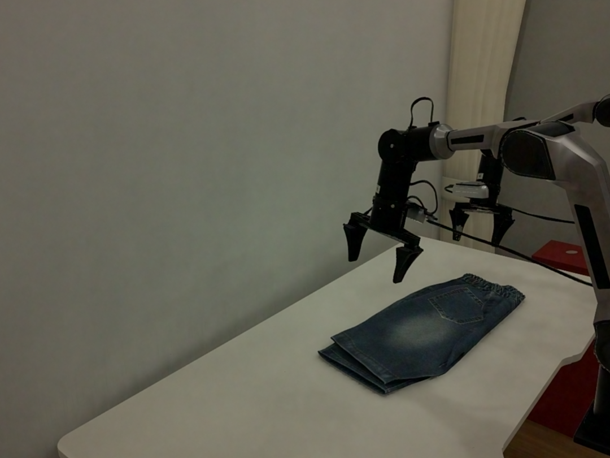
**Question:** Work out which of the spot at column 582, row 187 and the blue denim pants seen at column 423, row 344 is closer to the camera.
**Answer:** the spot at column 582, row 187

**Question:** Work out which of the spot at column 470, row 382 and the spot at column 598, row 165 is closer to the camera.
**Answer:** the spot at column 598, row 165

**Question:** Work out which of the spot at column 234, row 96 and the spot at column 95, row 261 is closer to the camera.
**Answer:** the spot at column 95, row 261

**Question:** I want to know how far the spot at column 166, row 12 is from the blue denim pants seen at column 423, row 344. In centimetres, please.
**Answer:** 79.5 centimeters

**Question:** Could you work out the distance between the spot at column 162, row 159 and the spot at column 598, row 165 in centimetres?
**Answer:** 70.6 centimeters

**Question:** Estimate how far from the lens the spot at column 166, row 12 is. In centimetres, please.
**Answer:** 97.6 centimeters

